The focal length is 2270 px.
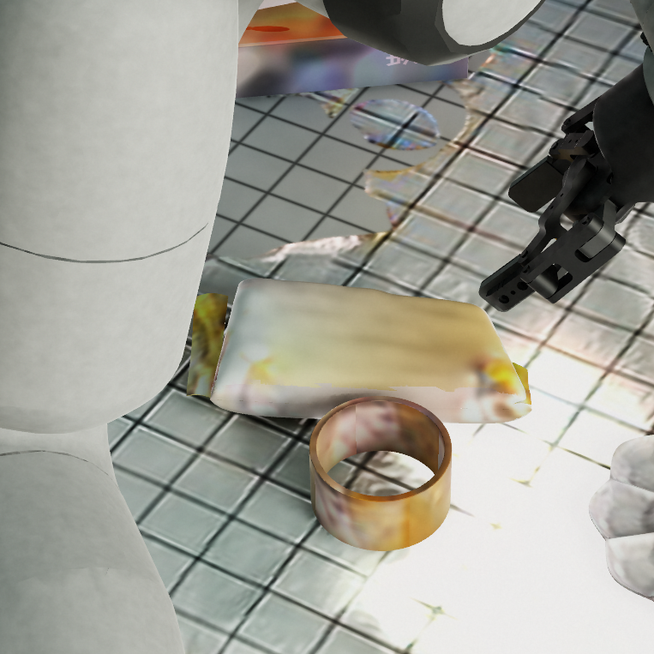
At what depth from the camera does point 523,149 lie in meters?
1.648

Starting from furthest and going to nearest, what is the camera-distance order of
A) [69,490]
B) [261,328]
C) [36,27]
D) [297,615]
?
[261,328] > [297,615] > [69,490] > [36,27]

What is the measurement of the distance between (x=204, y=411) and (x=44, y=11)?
2.496ft

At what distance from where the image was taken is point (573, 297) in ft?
5.035

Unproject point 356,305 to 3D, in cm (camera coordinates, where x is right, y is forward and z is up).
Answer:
(1.9, 146.7, 1.4)

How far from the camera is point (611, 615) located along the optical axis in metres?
1.339

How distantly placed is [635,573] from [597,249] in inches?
8.97

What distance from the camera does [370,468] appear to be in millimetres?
1426

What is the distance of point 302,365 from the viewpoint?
1.430 m

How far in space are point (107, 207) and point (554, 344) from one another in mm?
784

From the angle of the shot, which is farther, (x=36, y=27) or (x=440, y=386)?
(x=440, y=386)

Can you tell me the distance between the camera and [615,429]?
1446 mm

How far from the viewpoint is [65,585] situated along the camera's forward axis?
84.3 cm

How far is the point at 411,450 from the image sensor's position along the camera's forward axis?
142.7 cm

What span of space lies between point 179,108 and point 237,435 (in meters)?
0.718

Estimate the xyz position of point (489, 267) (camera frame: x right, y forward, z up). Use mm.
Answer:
(111, 1558, 41)

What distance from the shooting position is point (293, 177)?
1.630 metres

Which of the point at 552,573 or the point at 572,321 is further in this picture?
the point at 572,321

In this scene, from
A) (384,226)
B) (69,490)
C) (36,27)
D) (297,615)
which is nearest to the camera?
(36,27)

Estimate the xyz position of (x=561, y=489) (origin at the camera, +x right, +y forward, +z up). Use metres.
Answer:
(0.146, 1.411, -0.101)

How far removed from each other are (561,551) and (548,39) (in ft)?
1.686

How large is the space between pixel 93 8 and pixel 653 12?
449 mm

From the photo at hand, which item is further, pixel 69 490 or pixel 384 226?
pixel 384 226
